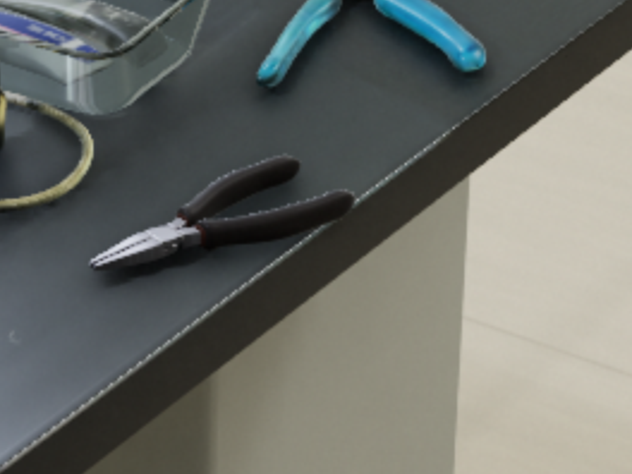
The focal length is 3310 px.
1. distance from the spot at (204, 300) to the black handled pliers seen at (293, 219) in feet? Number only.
0.2
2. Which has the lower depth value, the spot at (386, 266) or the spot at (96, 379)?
spot at (96, 379)
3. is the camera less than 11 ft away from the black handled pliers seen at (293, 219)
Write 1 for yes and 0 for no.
1
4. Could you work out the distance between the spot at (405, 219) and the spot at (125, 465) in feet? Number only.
1.8
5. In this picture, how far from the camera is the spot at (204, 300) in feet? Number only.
4.4
